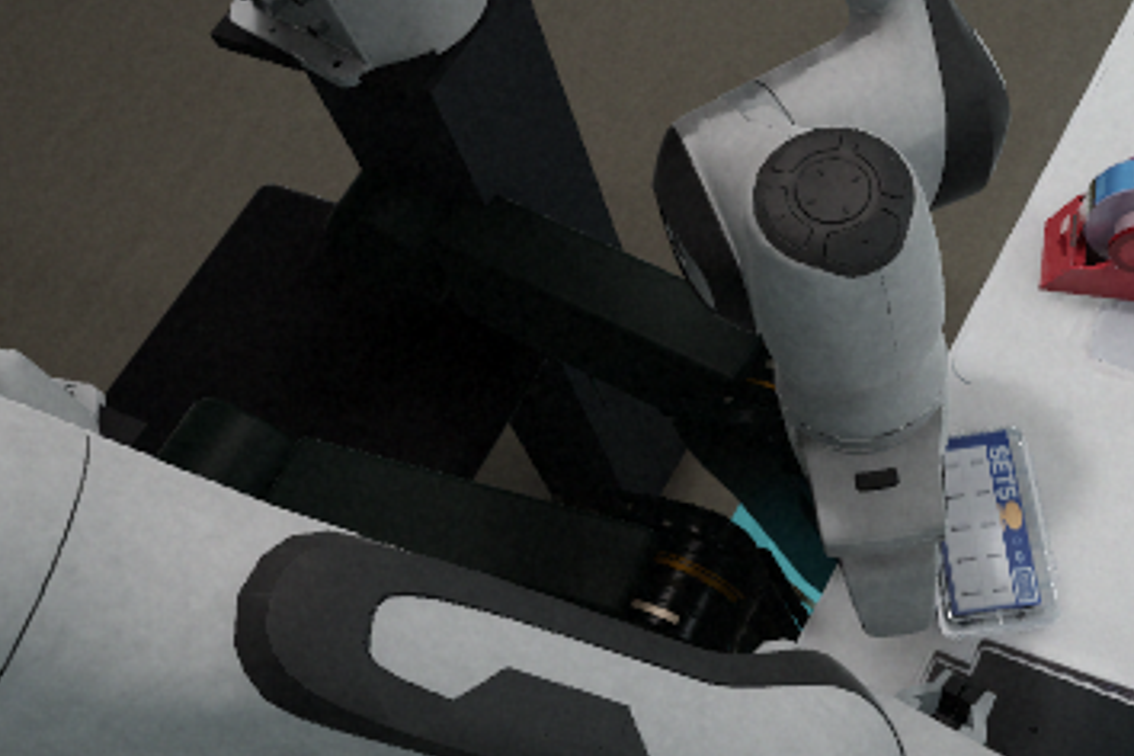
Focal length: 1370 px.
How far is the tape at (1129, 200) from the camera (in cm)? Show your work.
True size ≈ 9.0 cm
Opposite edges: (1116, 297), (1132, 157)
Apparent size = √((1132 - 1116)² + (297 - 157)²) = 141 px
Depth = focal length · true size / apparent size = 1370 · 9.0 / 141 = 87.4 cm
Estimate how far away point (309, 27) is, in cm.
107.1
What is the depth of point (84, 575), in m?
0.396
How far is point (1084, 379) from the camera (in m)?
0.868
